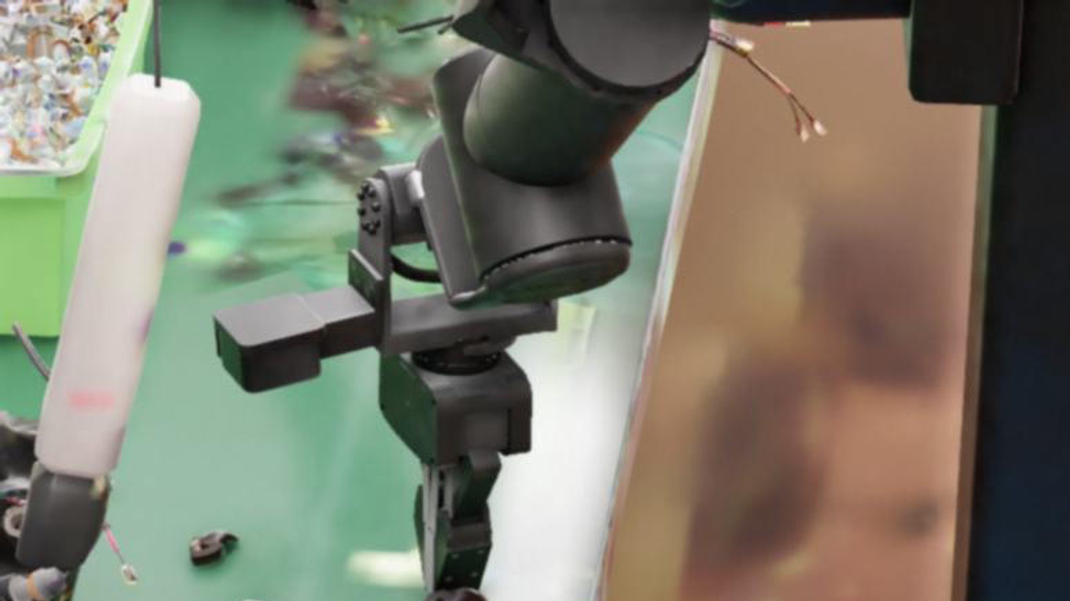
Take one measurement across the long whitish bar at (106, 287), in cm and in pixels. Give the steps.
True size ≈ 4.1 cm
Opposite edges: (72, 279), (157, 299)
Size in the image = √((157 - 72)² + (299 - 279)²) = 87 px
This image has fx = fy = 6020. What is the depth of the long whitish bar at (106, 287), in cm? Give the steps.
Depth = focal length · true size / size in the image = 6020 · 4.1 / 87 = 283.7 cm
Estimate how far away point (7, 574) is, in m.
2.935
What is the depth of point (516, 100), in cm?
286.9
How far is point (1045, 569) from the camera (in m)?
3.439
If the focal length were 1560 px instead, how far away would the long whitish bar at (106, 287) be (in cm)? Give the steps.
Depth = focal length · true size / size in the image = 1560 · 4.1 / 87 = 73.5 cm
